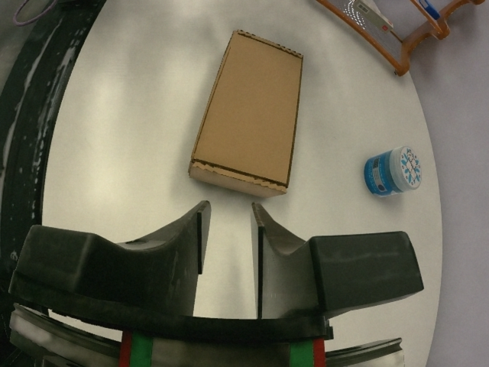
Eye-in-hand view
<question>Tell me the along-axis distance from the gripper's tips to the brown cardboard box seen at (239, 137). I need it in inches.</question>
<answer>Approximately 3.3in</answer>
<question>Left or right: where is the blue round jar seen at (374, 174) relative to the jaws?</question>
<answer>Right</answer>
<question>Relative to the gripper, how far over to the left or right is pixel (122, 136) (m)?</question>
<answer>0.127m left</answer>
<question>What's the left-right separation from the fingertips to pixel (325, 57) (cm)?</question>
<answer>15.0cm right</answer>
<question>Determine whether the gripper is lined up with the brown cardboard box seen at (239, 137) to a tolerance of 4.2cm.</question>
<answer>Yes</answer>
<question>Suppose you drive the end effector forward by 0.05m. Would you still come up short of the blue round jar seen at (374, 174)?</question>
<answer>Yes</answer>
